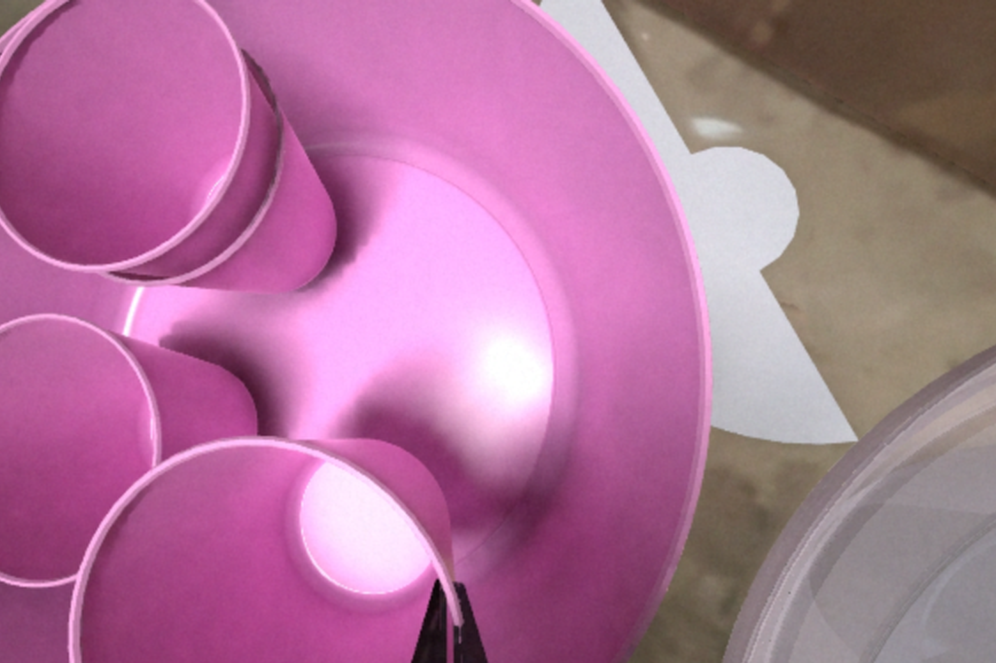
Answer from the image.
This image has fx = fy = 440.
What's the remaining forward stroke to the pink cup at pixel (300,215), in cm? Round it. Approximately 9 cm
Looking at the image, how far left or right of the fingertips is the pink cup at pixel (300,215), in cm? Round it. Left 5 cm
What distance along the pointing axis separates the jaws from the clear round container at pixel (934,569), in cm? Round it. Approximately 1 cm
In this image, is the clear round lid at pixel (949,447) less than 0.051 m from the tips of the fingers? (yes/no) No
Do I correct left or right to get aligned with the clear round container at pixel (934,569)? Right
